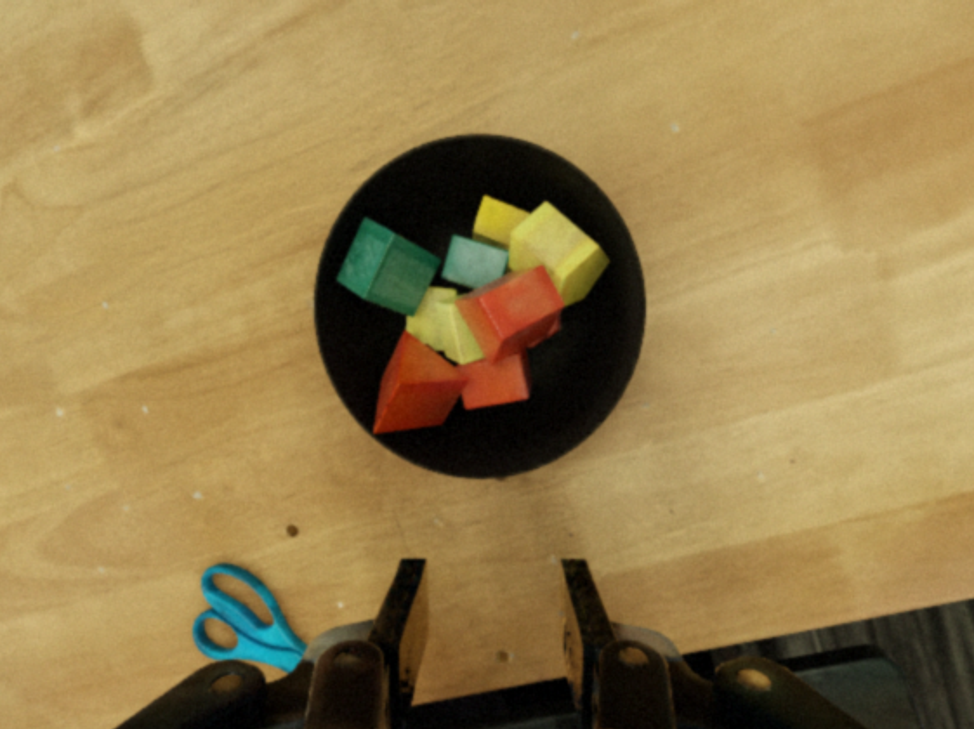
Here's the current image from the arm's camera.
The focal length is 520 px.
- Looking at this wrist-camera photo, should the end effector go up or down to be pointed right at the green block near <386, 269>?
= up
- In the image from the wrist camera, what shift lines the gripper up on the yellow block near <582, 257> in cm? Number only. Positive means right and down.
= (+4.3, -9.9)
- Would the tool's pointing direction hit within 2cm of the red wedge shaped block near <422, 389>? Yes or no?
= No.
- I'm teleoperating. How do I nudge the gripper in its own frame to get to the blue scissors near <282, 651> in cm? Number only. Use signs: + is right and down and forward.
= (-16.0, +17.4, +21.8)
